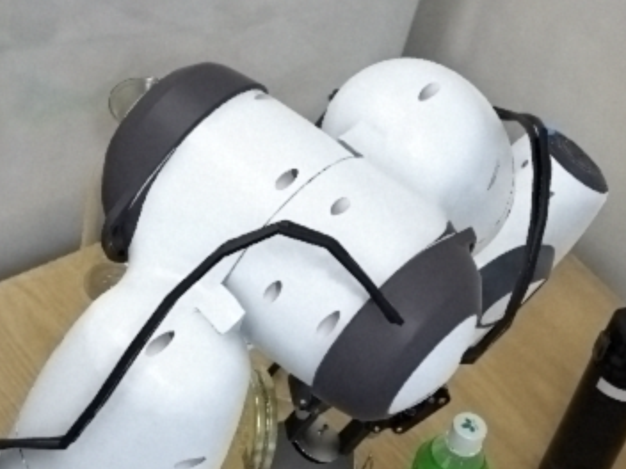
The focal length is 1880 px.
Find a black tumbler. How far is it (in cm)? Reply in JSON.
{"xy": [569, 450], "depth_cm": 177.7}
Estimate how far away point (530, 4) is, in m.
2.105
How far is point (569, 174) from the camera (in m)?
1.345
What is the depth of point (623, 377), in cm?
168.7
